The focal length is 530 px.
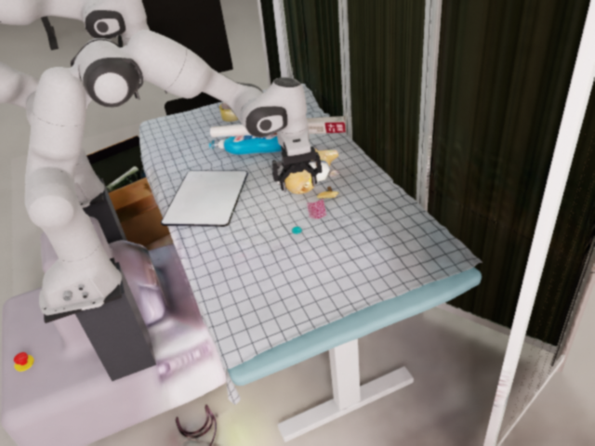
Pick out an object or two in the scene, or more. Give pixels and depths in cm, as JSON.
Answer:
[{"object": "whiteboard", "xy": [198, 204], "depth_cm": 174.2}, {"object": "long whitish cylinder", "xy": [216, 130], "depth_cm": 194.3}, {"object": "blue bottle", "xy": [257, 147], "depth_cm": 193.0}]

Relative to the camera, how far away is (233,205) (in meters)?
1.72

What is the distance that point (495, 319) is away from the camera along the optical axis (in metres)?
1.92

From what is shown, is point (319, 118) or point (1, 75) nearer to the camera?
point (1, 75)

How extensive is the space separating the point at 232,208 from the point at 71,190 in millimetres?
562

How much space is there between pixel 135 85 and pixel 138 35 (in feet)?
0.38

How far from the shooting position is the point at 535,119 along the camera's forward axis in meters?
1.41

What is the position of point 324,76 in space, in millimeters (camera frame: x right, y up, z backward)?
(114, 610, -2216)

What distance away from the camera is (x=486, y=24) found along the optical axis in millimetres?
1348

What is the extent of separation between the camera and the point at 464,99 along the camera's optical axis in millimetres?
1503

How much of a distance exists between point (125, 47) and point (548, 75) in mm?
1019

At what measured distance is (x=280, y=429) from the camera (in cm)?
177.0

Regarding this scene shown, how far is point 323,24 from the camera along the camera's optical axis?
6.746 feet

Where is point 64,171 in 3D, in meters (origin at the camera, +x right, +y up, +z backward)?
(-0.565, 0.125, -1.289)

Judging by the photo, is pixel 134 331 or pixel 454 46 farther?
pixel 134 331

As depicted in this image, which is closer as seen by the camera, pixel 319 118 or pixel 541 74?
pixel 541 74

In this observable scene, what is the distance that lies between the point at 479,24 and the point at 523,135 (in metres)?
0.33

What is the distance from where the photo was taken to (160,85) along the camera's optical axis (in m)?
1.22
